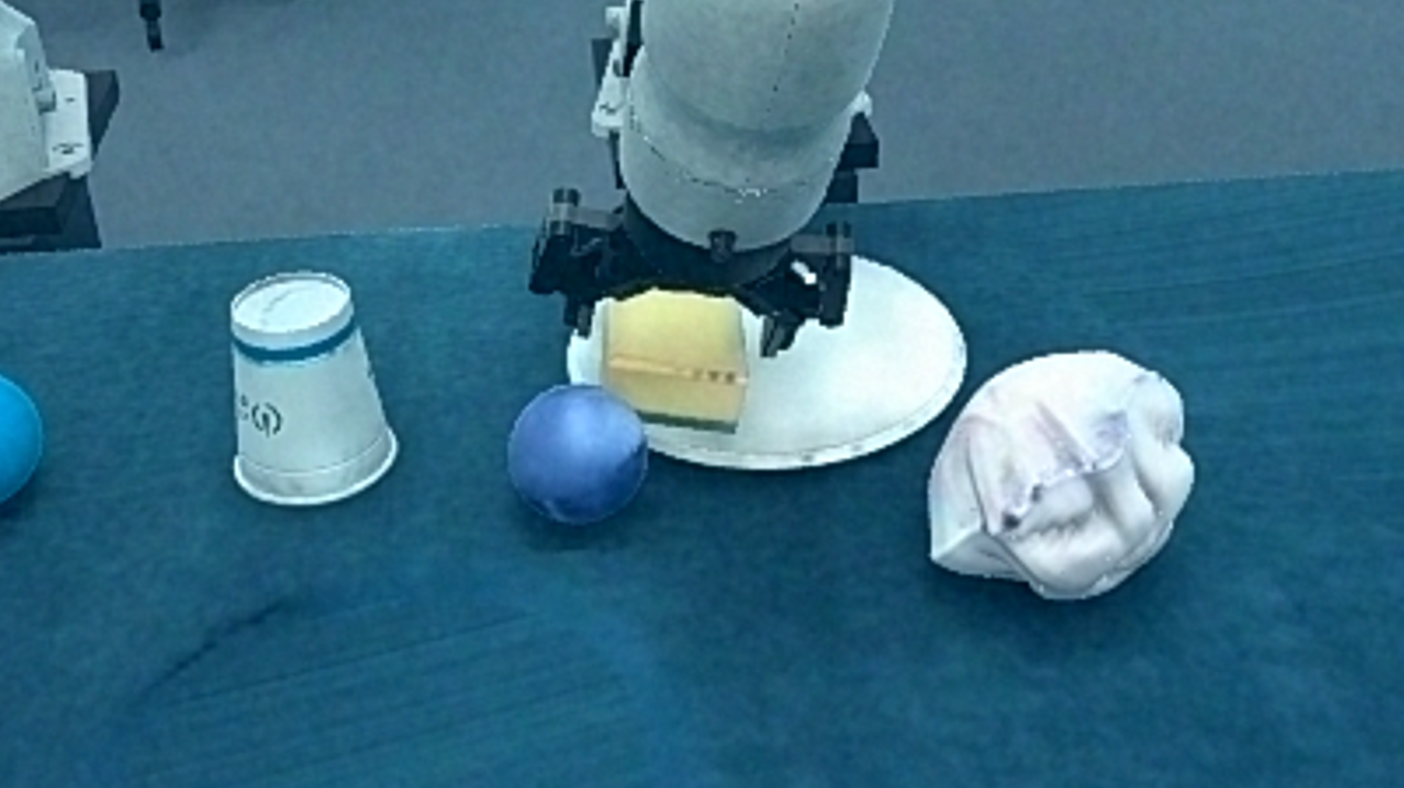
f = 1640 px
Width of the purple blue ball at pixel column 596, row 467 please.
Approx. 6.1 cm

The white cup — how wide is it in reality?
Approx. 6.1 cm

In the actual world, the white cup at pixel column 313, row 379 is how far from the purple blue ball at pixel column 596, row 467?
Approx. 13.6 cm

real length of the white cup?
Approx. 10.6 cm

